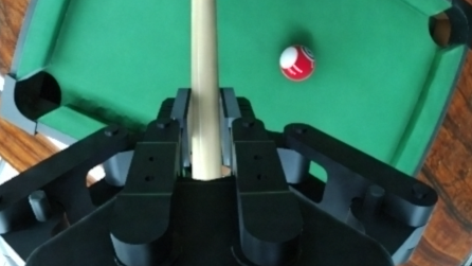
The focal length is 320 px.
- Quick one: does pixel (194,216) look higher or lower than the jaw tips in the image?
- lower
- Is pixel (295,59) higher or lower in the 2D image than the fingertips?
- higher
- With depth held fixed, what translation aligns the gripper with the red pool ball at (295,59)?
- right by 0.060 m, up by 0.009 m
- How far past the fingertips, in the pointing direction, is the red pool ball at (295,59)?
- 0.060 m
